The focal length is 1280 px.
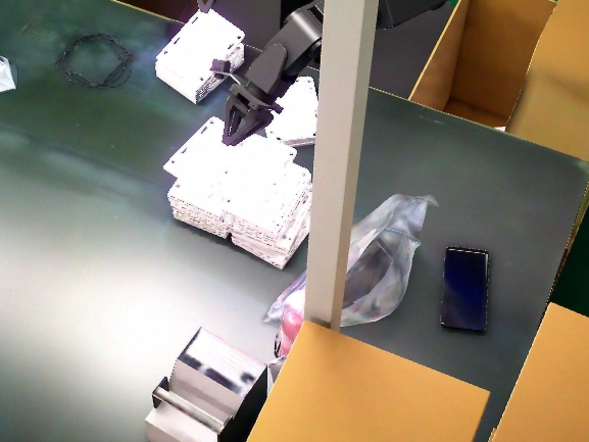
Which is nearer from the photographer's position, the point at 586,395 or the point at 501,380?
the point at 586,395

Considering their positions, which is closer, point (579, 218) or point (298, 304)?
point (298, 304)

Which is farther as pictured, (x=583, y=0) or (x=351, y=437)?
(x=583, y=0)

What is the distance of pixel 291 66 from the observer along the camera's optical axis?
2.16 m

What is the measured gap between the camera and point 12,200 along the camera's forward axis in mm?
2330

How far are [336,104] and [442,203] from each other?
1064 millimetres

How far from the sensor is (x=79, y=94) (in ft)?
8.08

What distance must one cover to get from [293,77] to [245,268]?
34.8cm

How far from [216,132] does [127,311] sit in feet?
1.21

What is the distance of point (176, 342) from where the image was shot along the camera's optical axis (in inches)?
86.07

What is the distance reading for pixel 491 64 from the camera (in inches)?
127.16

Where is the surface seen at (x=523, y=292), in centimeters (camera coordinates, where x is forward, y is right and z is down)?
(225.5, 40.2, 12.6)

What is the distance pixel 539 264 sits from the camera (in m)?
2.29

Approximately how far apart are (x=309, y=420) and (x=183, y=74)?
3.251ft

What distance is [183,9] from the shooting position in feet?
10.83

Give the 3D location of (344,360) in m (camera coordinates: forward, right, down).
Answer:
(1.669, 0.065, 0.182)

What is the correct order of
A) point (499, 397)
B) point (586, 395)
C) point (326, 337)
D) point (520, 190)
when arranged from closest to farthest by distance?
point (586, 395), point (326, 337), point (499, 397), point (520, 190)

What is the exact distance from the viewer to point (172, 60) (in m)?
2.44

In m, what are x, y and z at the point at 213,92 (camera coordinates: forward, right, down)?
(2.473, -0.155, -0.248)

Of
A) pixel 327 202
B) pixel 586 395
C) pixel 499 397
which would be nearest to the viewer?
pixel 327 202

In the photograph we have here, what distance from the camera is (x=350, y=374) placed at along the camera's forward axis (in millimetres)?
1659

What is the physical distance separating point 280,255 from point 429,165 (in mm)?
348

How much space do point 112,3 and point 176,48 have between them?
0.744ft
